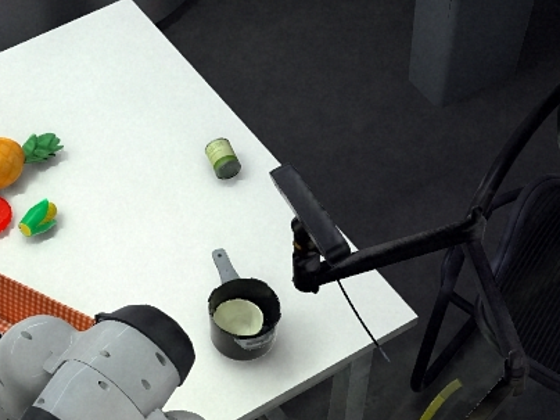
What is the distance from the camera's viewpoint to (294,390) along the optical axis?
244.1cm

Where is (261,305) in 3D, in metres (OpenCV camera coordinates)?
(-0.030, 0.156, 2.503)

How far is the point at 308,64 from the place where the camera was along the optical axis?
3.98 m

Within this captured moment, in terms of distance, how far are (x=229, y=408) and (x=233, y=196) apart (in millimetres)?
435

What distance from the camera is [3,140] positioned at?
264.3cm

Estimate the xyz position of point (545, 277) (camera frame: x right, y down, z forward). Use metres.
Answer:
(0.514, 0.132, 2.992)

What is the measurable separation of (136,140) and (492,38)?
52.85 inches

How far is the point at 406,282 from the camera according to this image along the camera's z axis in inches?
139.30

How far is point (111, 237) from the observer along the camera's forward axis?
2612 mm

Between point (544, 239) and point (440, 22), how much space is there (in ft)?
2.77

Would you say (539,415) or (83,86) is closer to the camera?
(83,86)

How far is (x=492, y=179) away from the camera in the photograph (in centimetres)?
288.9

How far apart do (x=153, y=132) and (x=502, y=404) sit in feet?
3.21

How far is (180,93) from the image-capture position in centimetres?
283.5

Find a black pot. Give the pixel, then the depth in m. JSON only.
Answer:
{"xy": [252, 287], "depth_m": 2.478}

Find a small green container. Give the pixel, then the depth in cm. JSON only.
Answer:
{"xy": [226, 157], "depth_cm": 267.7}

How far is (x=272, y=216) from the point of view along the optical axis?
265.5cm

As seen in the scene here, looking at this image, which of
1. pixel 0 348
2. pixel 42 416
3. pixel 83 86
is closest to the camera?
pixel 42 416

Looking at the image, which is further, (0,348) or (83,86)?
(83,86)
